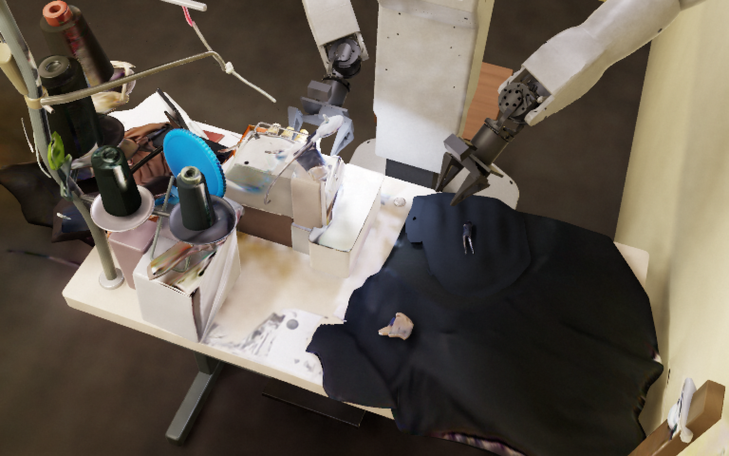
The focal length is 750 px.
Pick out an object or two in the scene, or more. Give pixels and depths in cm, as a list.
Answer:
- black thread cone (118, 169): 111.0 cm
- dark garment (513, 255): 143.2 cm
- thread stand (20, 65): 98.9 cm

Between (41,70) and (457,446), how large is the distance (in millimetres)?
1414

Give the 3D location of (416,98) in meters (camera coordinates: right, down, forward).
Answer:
(0.102, -0.255, 1.475)

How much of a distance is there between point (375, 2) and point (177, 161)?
2.131 meters

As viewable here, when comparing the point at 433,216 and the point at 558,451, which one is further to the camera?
the point at 433,216

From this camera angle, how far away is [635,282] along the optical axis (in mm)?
1426

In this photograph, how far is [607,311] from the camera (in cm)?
137.7

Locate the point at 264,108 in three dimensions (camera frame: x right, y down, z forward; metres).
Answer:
(-0.368, -0.438, 2.753)

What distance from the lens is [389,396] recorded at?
127.5 centimetres

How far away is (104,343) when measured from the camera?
7.075ft

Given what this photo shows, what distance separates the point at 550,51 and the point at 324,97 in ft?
1.410

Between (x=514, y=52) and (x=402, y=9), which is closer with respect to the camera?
(x=402, y=9)

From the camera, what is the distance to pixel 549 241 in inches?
57.88

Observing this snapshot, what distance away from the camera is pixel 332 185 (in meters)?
1.345

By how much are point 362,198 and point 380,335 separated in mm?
269

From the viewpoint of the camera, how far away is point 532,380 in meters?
1.268

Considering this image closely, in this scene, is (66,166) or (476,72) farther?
(476,72)

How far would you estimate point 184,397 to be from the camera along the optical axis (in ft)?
6.773
